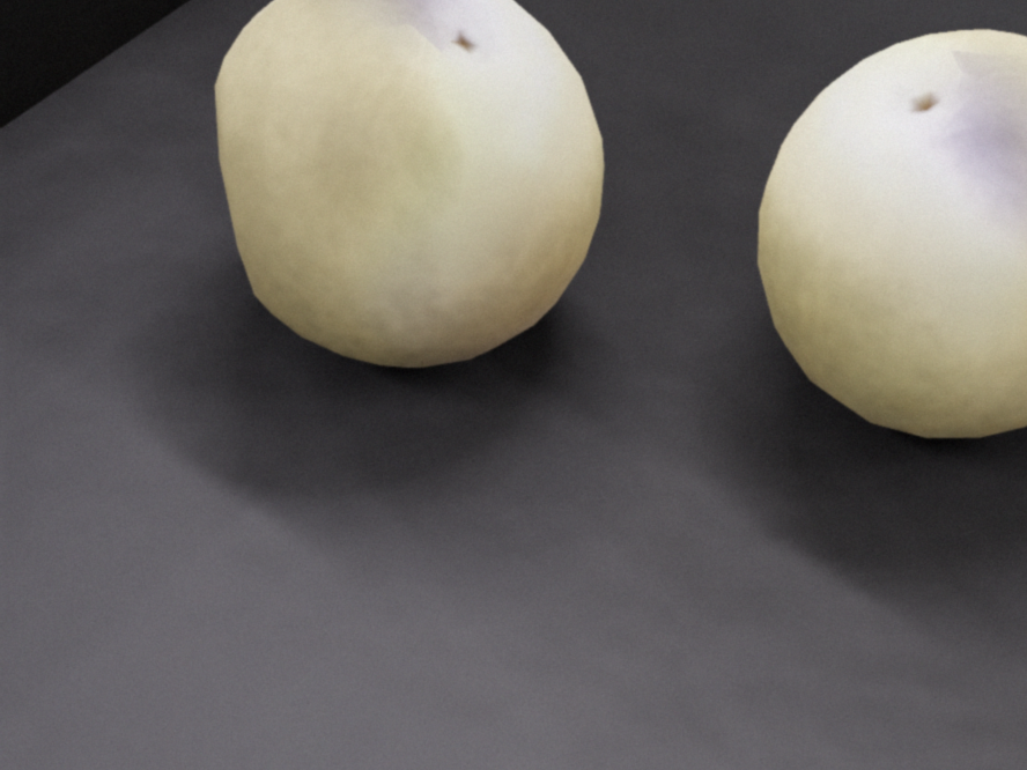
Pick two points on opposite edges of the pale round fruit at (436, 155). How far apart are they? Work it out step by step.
True span ≈ 7.7 cm
Opposite edges: (228, 199), (596, 122)
Apparent span = sqrt((596 - 228)^2 + (199 - 122)^2) = 376 px
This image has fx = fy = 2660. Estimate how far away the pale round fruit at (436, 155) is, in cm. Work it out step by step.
Depth = focal length * true span / apparent span = 2660 * 7.7 / 376 = 54.5 cm
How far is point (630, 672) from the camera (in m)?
0.53
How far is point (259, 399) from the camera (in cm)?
57.3
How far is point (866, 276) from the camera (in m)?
0.52
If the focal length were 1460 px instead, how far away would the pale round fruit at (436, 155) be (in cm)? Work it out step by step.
Depth = focal length * true span / apparent span = 1460 * 7.7 / 376 = 29.9 cm
